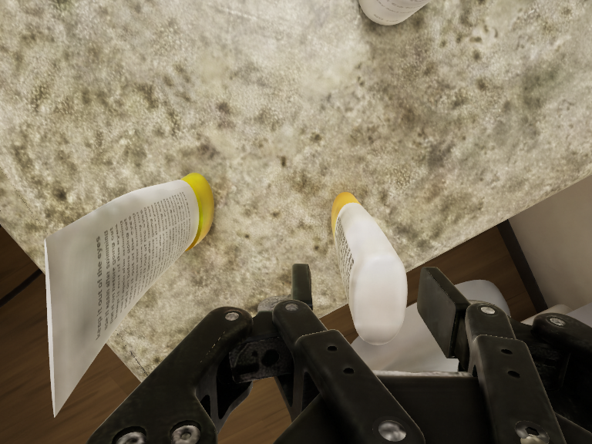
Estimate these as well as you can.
Looking at the white bottle near (380, 314) and point (257, 241), the camera sits closer to the white bottle near (380, 314).
The picture puts the white tube near (132, 247) at a depth of 149 mm.
The camera sees point (331, 279) at a depth of 276 mm.
Taking depth into account, the white bottle near (380, 314) and point (409, 190) are 128 mm apart.
Point (409, 190) is at a depth of 256 mm.
Point (442, 348) has a depth from the camera of 140 mm.
Measured in 3D, the distance from the white tube near (132, 247) to point (564, 413) is 155 mm.
